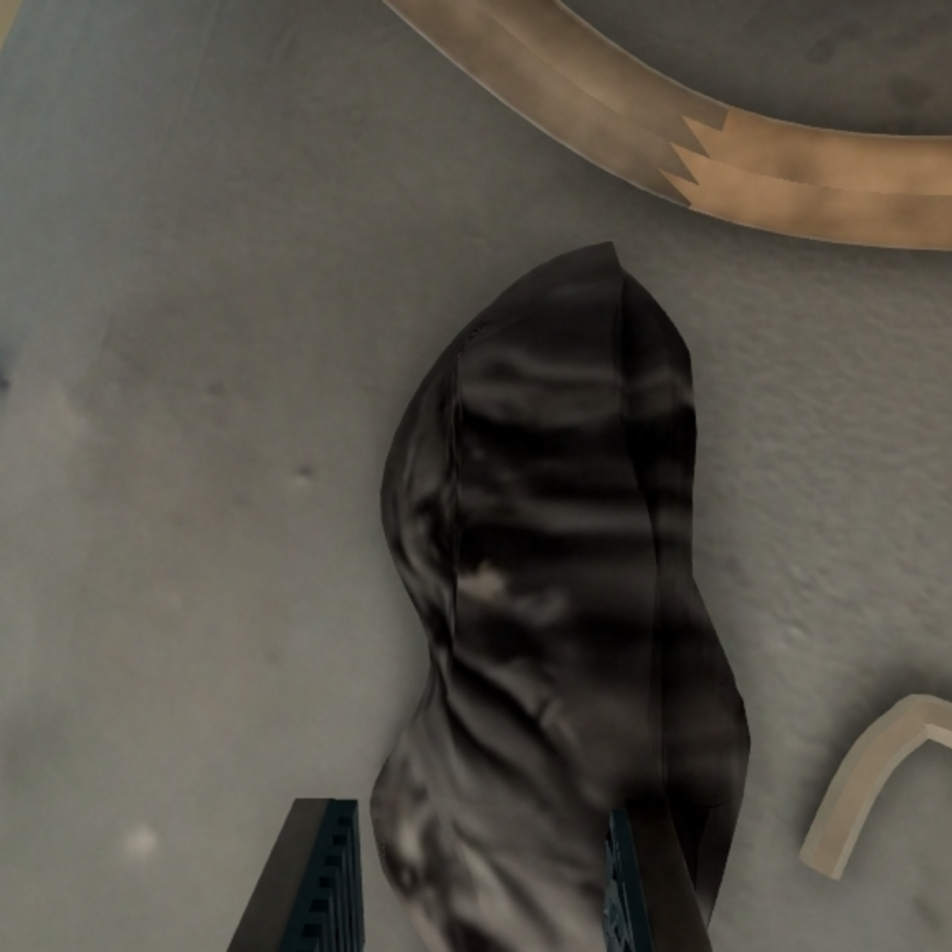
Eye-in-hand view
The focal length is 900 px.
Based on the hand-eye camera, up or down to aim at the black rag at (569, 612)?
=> Up.
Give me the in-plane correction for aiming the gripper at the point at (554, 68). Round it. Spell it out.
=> One centimetre right, then twelve centimetres up.
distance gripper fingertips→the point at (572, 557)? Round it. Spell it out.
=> Five centimetres.
